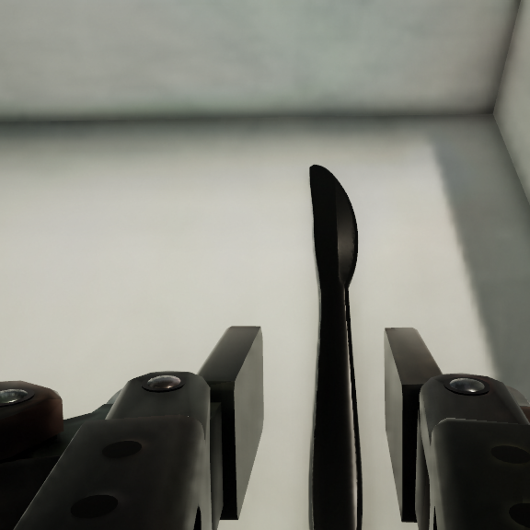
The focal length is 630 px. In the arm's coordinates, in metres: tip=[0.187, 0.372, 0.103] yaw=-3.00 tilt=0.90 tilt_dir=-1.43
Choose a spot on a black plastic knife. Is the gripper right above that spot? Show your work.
Black plastic knife: at (336, 274)
Where the gripper would land: (316, 471)
Error right in the picture ≈ 0.007 m
Error up in the picture ≈ 0.069 m
Picture right, in the arm's axes = (cos(yaw), sin(yaw)) = (cos(-3.00), sin(-3.00)) = (-0.990, -0.141)
Picture up, in the arm's axes = (-sin(yaw), cos(yaw)) = (0.141, -0.990)
Move = error right · picture right + error up · picture up = 0.007 · (-0.990, -0.141) + 0.069 · (0.141, -0.990) = (0.003, -0.069) m
New position = tip + move = (0.187, 0.372) + (0.003, -0.069) = (0.190, 0.303) m
Distance to move = √(0.003² + (-0.069)²) = 0.069 m
Lined up (within 0.02 m)? 0.069 ≥ 0.02, so no
